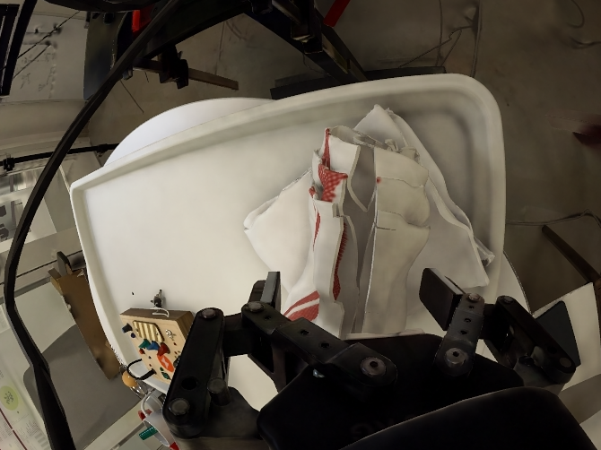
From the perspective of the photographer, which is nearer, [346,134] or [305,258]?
[346,134]

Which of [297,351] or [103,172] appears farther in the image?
[103,172]

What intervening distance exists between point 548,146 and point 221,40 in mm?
1362

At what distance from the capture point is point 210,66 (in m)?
1.06

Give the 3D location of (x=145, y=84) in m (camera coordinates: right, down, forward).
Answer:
(-0.869, -0.815, 1.243)

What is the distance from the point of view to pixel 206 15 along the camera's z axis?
0.21m

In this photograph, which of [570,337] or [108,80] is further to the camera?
[570,337]

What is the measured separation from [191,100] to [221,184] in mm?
1119

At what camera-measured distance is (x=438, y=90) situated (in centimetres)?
15.3

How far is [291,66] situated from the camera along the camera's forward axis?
926mm

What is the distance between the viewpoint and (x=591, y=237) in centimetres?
60.0

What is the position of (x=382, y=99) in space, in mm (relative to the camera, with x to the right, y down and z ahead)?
(59, -90, 176)

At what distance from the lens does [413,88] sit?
0.522 ft

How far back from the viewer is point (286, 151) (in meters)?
0.23

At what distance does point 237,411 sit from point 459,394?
0.207 feet

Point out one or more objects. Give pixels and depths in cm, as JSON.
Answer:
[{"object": "red striped crumpled towel", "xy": [363, 245], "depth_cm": 15.3}]

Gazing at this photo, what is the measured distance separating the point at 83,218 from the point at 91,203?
0.04 meters

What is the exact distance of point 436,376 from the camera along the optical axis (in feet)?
0.20
